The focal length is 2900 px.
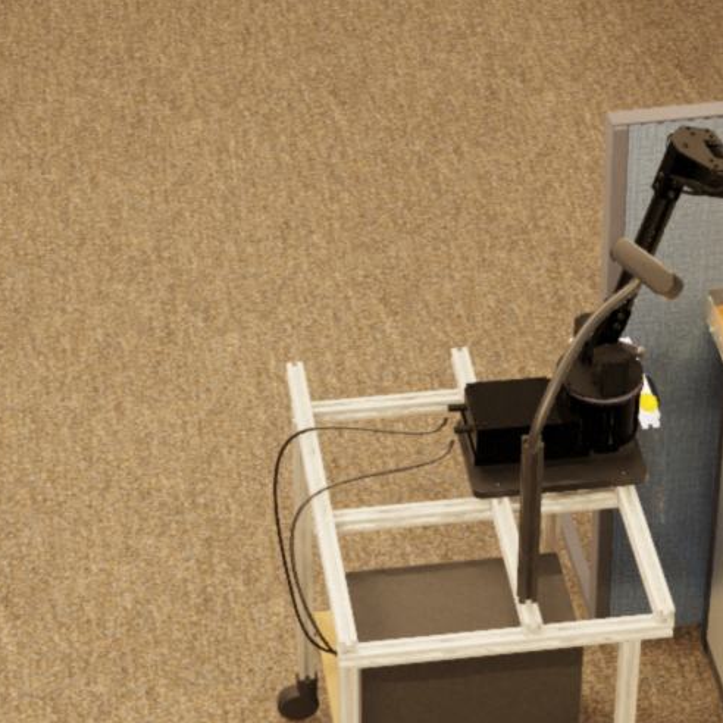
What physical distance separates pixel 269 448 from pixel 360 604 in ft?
3.069

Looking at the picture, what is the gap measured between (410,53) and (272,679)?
1.565 metres

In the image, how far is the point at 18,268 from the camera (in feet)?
14.845

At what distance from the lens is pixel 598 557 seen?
148.82 inches

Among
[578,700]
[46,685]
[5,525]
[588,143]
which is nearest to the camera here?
[578,700]

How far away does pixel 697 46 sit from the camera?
5039mm

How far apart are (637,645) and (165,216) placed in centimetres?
169.8

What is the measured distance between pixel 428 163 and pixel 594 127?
0.984 ft

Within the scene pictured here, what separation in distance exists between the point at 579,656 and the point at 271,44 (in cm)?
207.4

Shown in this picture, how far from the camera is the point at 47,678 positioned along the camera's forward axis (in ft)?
12.468

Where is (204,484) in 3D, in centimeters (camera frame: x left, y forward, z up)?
(22.1, 410.9, -17.3)

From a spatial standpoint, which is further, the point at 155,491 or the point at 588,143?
the point at 588,143

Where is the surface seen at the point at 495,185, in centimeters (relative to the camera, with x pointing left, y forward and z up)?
(-21.8, 469.9, 28.5)

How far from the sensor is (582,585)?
153.93 inches

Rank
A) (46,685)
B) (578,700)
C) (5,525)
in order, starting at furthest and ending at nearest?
(5,525)
(46,685)
(578,700)

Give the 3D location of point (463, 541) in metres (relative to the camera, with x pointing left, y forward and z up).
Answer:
(-0.141, 4.009, -0.248)

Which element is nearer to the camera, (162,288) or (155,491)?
(155,491)

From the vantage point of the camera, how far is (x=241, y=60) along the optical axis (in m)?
5.007

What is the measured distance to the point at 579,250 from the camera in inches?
179.34

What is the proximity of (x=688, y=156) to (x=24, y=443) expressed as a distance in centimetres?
140.9

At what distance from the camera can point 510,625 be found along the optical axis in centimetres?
322.8

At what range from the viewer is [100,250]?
14.965 ft

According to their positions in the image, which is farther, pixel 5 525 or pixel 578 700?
pixel 5 525
